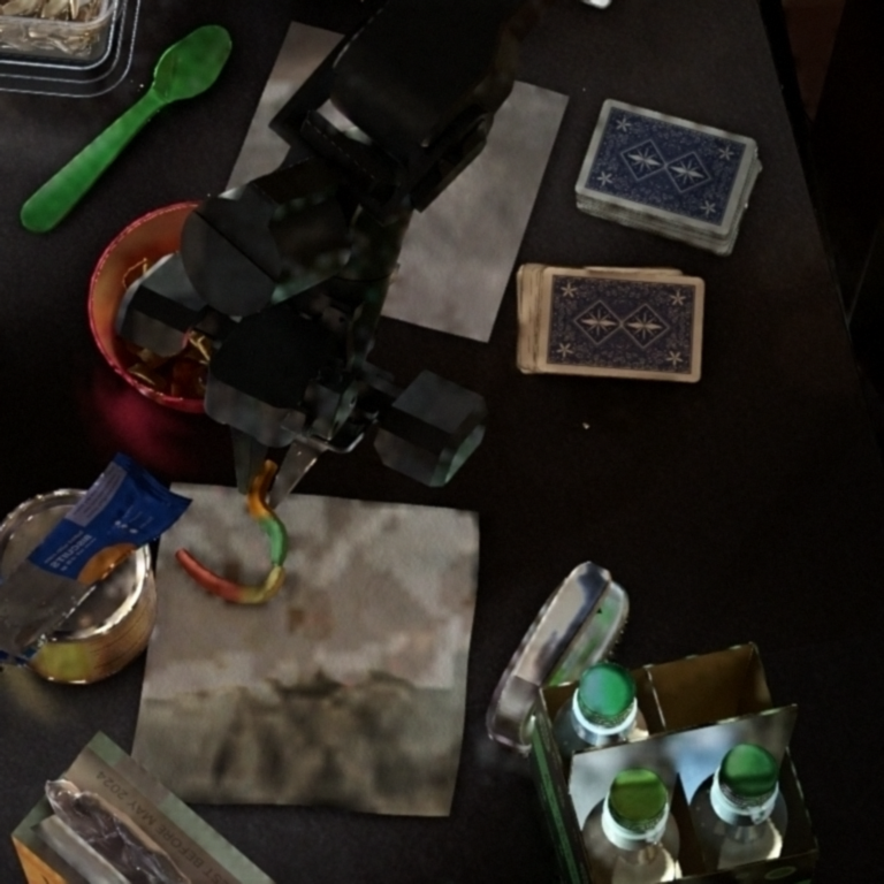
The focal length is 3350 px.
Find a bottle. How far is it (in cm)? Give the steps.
Pixel: (648, 791)
Opposite edges: (637, 768), (637, 830)
Apparent span = 830 - 768 = 62 px
Real span ~ 2.9 cm
Distance from the camera = focal length * real span / apparent span = 3350 * 2.9 / 62 = 156.7 cm
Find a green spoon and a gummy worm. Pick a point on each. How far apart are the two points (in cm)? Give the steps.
Green spoon: at (177, 63), depth ~ 189.0 cm
Gummy worm: at (258, 498), depth ~ 172.3 cm
Gap across the image ~ 24.9 cm
Depth gap = 189.0 - 172.3 = 16.7 cm
Distance = sqrt(gap across the image**2 + depth gap**2) = sqrt(24.9**2 + 16.7**2) = 30.0 cm
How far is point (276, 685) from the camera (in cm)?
174.2
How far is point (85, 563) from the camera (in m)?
1.692
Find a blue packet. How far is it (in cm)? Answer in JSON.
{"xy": [104, 541], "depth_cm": 169.5}
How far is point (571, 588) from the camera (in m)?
1.703
